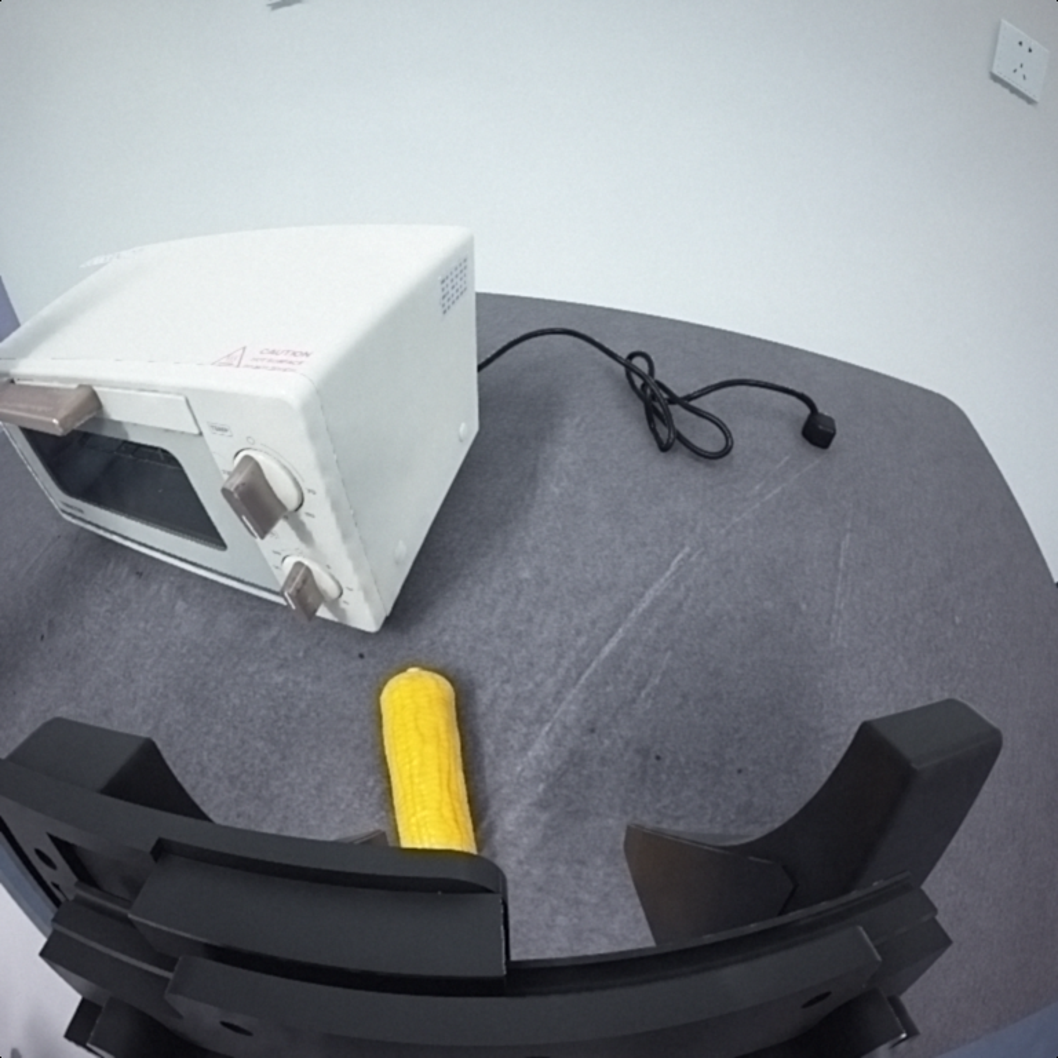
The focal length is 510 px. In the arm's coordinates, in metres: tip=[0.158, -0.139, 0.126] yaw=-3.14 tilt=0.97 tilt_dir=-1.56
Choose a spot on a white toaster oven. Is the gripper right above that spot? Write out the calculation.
White toaster oven: at (139, 386)
Where the gripper would land: (506, 864)
Gap right in the image: about -0.168 m
Gap up in the image: about 0.160 m
Image right, in the arm's axes = (cos(yaw), sin(yaw)) = (cos(-3.14), sin(-3.14)) = (-1.000, -0.002)
Image up, in the arm's axes = (-sin(yaw), cos(yaw)) = (0.002, -1.000)
Move = gap right * image right + gap up * image up = -0.168 * (-1.000, -0.002) + 0.160 * (0.002, -1.000) = (0.168, -0.160) m
Target = tip + move = (0.158, -0.139) + (0.168, -0.160) = (0.326, -0.299) m
Length of the move = sqrt(0.168^2 + (-0.160)^2) = 0.232 m
Lined up (within 0.02 m)? 0.232 >= 0.02, so no
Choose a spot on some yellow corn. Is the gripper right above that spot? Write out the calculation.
Yellow corn: at (433, 714)
Where the gripper would land: (506, 864)
Gap right in the image: about -0.037 m
Gap up in the image: about 0.079 m
Image right, in the arm's axes = (cos(yaw), sin(yaw)) = (cos(-3.14), sin(-3.14)) = (-1.000, -0.002)
Image up, in the arm's axes = (-sin(yaw), cos(yaw)) = (0.002, -1.000)
Move = gap right * image right + gap up * image up = -0.037 * (-1.000, -0.002) + 0.079 * (0.002, -1.000) = (0.037, -0.079) m
Target = tip + move = (0.158, -0.139) + (0.037, -0.079) = (0.195, -0.218) m
Length of the move = sqrt(0.037^2 + (-0.079)^2) = 0.087 m
Lined up (within 0.02 m)? 0.087 >= 0.02, so no
